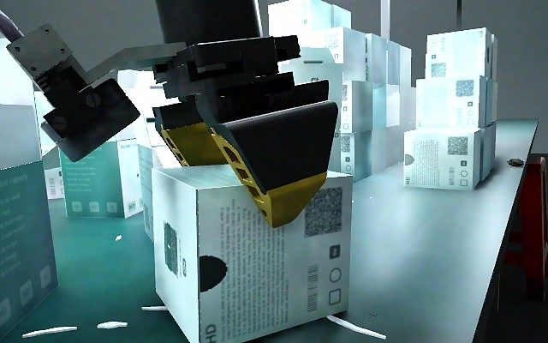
Query: Estimate the camera's range to the white box near (301, 261). Tell me briefly.
Result: Looks like 0.228 m.
Query: Along the viewing direction, how far away is point (294, 317)? Tell me briefly.
Result: Approximately 0.230 m.
Query: Point (344, 298) or point (92, 239), which one's closer? Tell me briefly.
Result: Point (344, 298) is in front.
Query: whats closer to the camera point (328, 292) or point (343, 171)
Tell me briefly.
Result: The closer one is point (328, 292).
